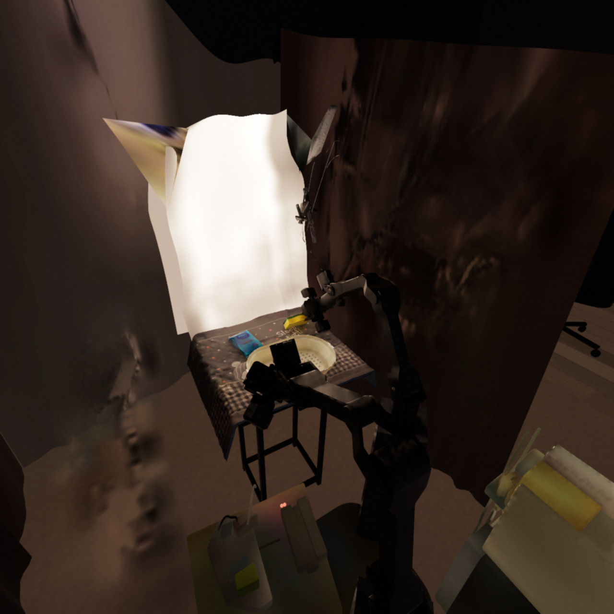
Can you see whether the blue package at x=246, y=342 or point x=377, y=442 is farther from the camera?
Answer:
the blue package at x=246, y=342
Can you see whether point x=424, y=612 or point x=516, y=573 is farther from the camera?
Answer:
point x=516, y=573
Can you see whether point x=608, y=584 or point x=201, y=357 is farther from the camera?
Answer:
point x=201, y=357
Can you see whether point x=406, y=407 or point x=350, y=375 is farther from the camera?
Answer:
point x=350, y=375
